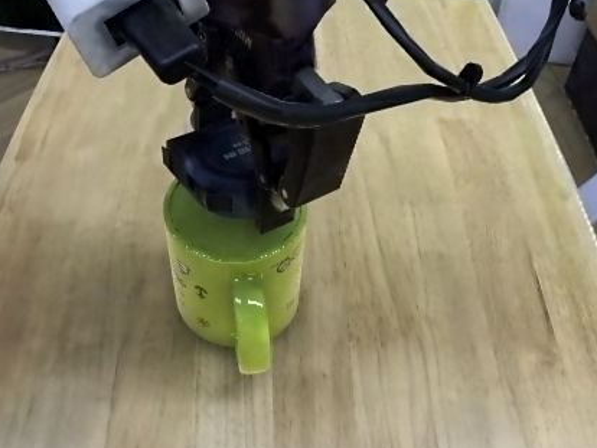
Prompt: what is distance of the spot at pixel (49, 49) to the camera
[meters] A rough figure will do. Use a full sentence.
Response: Seen from the camera, the spot at pixel (49, 49) lies at a depth of 1.66 meters.

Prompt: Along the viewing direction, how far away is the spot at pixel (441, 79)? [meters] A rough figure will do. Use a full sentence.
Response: Along the camera's viewing axis, the spot at pixel (441, 79) is 0.18 meters out.

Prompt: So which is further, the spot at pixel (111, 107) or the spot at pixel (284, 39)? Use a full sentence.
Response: Of the spot at pixel (111, 107) and the spot at pixel (284, 39), the one farther from the camera is the spot at pixel (111, 107).

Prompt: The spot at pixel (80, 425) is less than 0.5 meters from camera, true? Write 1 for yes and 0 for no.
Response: 1

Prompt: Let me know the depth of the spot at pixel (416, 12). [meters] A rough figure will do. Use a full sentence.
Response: The camera sees the spot at pixel (416, 12) at a depth of 0.69 meters.

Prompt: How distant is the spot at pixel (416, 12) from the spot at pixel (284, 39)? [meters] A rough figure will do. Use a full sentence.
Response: As the crow flies, the spot at pixel (284, 39) to the spot at pixel (416, 12) is 0.51 meters.

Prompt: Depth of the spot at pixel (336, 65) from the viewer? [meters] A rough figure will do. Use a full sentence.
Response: Seen from the camera, the spot at pixel (336, 65) lies at a depth of 0.61 meters.

